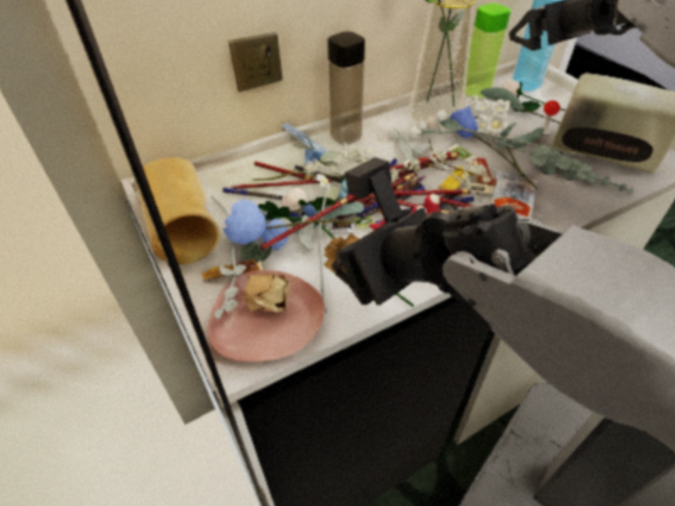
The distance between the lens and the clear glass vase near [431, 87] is 96 cm.
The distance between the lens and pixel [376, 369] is 77 cm.
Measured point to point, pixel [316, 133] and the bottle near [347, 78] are 16 cm apart.
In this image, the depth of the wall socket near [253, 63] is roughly 85 cm.
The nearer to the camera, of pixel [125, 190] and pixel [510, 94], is pixel [125, 190].
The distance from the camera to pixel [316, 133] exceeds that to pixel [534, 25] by 15 cm.
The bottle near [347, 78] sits 88 cm from the camera.
